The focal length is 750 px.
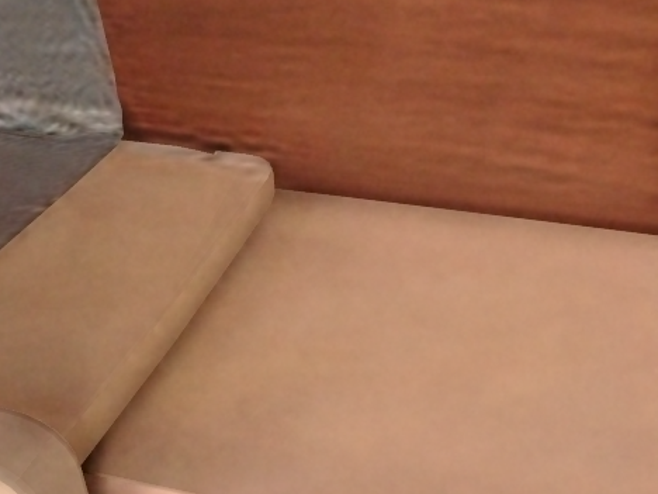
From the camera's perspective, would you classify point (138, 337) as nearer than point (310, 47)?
Yes

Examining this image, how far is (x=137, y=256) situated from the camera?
0.456 feet

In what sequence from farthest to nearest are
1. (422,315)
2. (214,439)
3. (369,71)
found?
1. (369,71)
2. (422,315)
3. (214,439)

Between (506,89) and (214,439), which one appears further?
(506,89)

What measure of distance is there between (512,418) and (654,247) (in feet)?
0.202

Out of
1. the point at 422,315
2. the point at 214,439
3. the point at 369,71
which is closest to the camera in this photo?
the point at 214,439

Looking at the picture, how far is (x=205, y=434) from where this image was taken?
0.112 metres

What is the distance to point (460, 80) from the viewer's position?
152 millimetres

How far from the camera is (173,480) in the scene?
0.105 metres

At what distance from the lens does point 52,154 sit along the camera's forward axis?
0.577 ft

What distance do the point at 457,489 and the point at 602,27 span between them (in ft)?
0.295

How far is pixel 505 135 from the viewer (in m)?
0.156

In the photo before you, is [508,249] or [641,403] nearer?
[641,403]

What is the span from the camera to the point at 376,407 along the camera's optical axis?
0.116 meters

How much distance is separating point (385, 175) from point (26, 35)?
0.288 ft

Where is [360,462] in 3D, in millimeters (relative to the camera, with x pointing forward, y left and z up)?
(107, -5, -30)

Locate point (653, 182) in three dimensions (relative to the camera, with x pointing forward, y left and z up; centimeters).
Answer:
(15.1, -6.7, 1.3)

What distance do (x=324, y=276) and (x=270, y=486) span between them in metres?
0.050

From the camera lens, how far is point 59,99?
0.598ft

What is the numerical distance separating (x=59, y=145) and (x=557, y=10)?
0.115 m

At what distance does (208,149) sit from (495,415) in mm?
97

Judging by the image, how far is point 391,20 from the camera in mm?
150

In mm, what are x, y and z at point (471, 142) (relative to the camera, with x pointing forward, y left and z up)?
(159, -30, 22)
